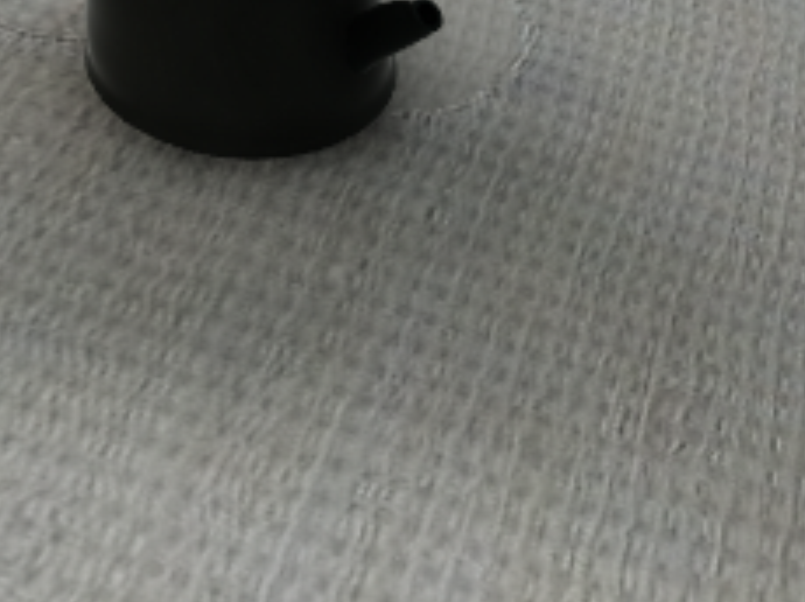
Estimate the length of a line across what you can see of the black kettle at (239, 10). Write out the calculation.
True size ≈ 10.6 cm
Opposite edges: (84, 10), (440, 10)
Size in the image = 440 − 84 = 356 px
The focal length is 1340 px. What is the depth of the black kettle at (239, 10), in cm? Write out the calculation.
Distance = focal length × true size ÷ size in the image = 1340 × 10.6 ÷ 356 = 39.9 cm
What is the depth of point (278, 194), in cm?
40.6
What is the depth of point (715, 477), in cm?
36.4
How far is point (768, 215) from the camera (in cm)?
43.0
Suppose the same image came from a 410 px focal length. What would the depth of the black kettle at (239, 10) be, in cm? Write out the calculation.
Distance = focal length × true size ÷ size in the image = 410 × 10.6 ÷ 356 = 12.2 cm
